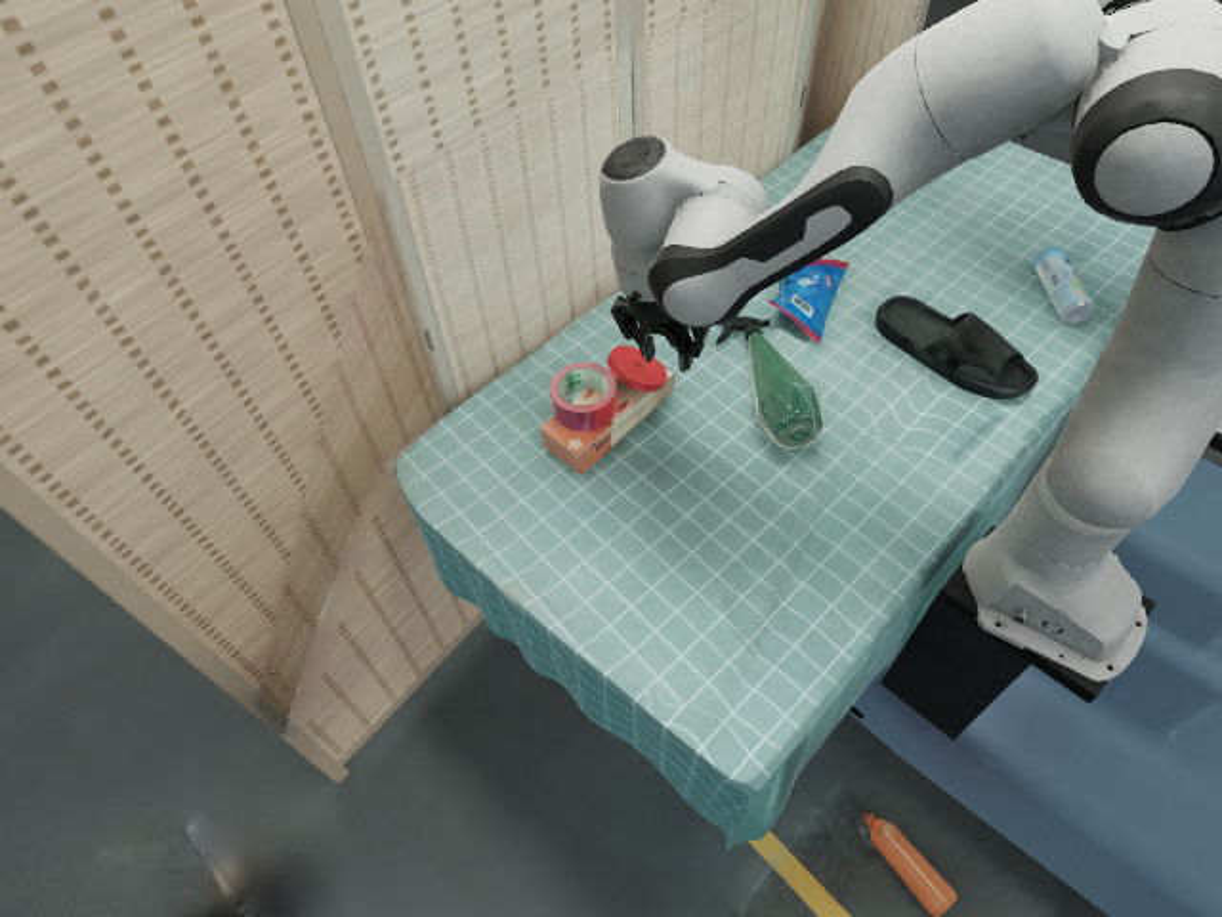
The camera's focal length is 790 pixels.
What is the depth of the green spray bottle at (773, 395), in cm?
119.2
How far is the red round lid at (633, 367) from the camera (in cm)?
121.6
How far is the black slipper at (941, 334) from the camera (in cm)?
128.7
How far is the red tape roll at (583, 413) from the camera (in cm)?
124.8
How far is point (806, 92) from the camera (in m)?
1.61
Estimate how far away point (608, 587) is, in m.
1.09
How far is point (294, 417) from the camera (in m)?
1.05
